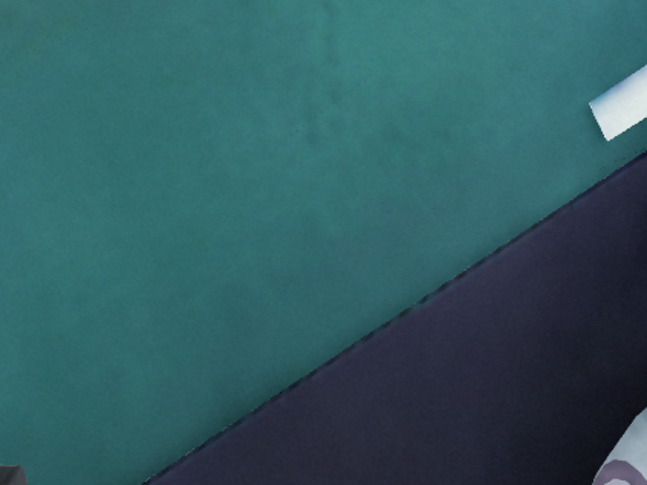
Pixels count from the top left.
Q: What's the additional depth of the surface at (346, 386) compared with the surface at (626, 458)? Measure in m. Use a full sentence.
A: How much farther the surface at (346, 386) is than the surface at (626, 458) from the camera: 0.043 m.
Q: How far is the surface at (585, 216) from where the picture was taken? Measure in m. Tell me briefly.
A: The surface at (585, 216) is at a depth of 0.228 m.
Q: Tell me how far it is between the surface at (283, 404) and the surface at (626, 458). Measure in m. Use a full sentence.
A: The Euclidean distance from the surface at (283, 404) to the surface at (626, 458) measures 0.066 m.
